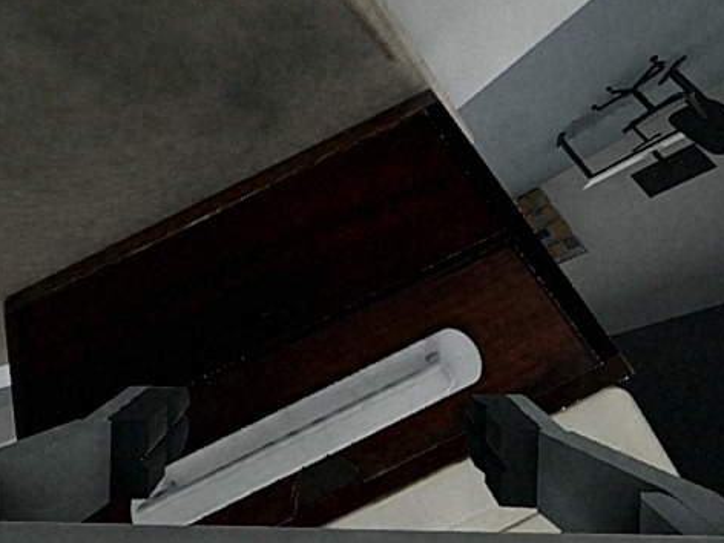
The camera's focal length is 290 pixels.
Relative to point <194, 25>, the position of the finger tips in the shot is lower.
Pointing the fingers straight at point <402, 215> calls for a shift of 4.6 centimetres to the right and 6.5 centimetres up.
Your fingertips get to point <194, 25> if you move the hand 5.2 centimetres to the left, 13.2 centimetres up and 2.9 centimetres forward.
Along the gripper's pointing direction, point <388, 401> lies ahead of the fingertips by 4.6 centimetres.
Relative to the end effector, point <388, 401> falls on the right.
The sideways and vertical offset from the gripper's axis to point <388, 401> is 2.6 centimetres to the right and 2.3 centimetres down.
